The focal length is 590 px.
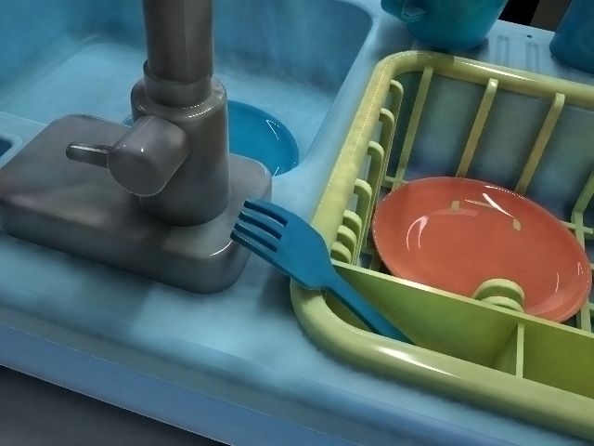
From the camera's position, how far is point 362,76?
10.95 inches

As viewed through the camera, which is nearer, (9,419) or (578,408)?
(578,408)

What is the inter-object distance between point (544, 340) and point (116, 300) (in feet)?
0.43

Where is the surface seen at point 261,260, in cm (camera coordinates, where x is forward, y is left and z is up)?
(19.1, 1.2, -1.2)

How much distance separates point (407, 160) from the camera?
1.017ft

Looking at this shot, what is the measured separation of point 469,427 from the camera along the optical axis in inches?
6.12

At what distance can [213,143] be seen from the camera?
0.528ft

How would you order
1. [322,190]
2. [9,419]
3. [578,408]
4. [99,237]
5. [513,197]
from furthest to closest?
[513,197] > [9,419] > [322,190] > [99,237] > [578,408]

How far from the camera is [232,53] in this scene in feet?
1.25

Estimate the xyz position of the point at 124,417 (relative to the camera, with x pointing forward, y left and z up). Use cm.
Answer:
(25.1, 7.4, -8.3)

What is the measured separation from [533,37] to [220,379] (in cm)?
26.4

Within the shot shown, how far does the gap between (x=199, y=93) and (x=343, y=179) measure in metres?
0.07

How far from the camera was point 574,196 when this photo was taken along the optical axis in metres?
0.30

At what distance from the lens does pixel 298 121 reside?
0.35 m

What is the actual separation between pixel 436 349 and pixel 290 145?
155 mm

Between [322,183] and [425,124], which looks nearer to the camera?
[322,183]

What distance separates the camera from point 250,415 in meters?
0.21
